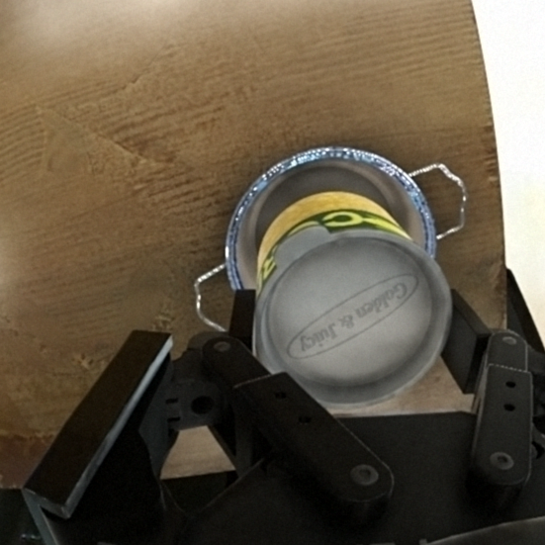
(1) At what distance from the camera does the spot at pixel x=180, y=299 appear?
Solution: 256 mm.
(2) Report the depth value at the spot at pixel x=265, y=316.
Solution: 152 mm.
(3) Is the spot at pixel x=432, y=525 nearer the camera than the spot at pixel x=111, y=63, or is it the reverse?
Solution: The spot at pixel x=432, y=525.
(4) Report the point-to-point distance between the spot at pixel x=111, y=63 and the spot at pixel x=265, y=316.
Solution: 152 mm.
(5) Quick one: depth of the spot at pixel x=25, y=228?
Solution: 239 mm.
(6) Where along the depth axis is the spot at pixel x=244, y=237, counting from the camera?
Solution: 239 mm.
